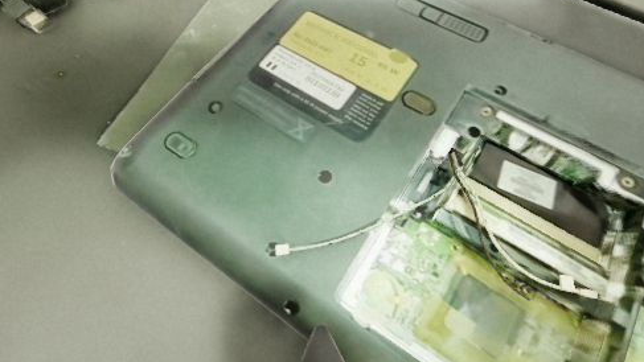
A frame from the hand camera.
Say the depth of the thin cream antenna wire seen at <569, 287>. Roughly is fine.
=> About 0.10 meters
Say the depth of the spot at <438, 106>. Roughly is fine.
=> About 0.13 meters
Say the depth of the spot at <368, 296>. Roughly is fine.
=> About 0.10 meters
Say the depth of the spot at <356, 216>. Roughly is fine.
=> About 0.11 meters
